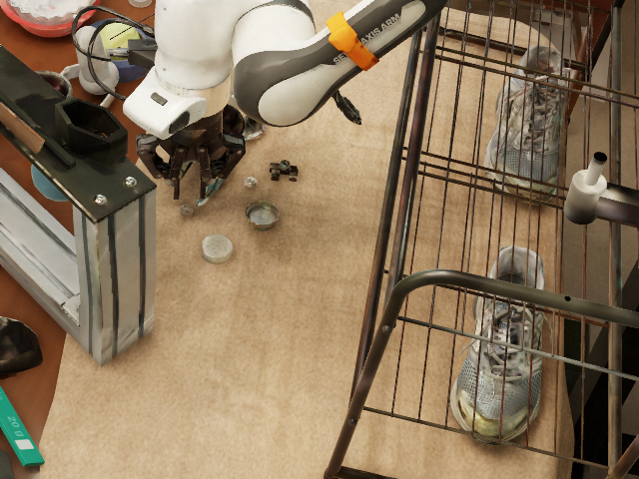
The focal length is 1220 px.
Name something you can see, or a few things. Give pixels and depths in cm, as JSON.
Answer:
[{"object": "black shoe rack", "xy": [394, 293], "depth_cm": 111.0}, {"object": "green packet", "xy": [9, 415], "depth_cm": 138.0}]

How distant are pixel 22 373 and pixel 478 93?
0.803 m

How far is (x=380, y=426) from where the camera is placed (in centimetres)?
144.5

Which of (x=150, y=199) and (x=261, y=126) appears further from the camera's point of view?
(x=261, y=126)

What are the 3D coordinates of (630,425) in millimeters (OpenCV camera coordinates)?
(614, 368, 2415)

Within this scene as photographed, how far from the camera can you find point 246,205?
1643 millimetres

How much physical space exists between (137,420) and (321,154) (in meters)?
0.497

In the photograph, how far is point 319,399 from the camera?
4.788ft

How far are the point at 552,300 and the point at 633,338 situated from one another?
0.828m

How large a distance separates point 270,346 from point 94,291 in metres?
0.249

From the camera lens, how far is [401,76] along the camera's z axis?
184.1 centimetres

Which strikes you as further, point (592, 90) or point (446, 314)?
point (592, 90)

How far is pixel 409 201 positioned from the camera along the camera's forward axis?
1247 millimetres

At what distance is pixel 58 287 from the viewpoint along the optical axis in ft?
4.859

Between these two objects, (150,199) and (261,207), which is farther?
(261,207)

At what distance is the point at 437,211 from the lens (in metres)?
1.674

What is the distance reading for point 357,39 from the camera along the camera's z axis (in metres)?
1.273

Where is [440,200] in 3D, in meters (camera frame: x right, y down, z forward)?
(0.167, -0.054, 1.687)
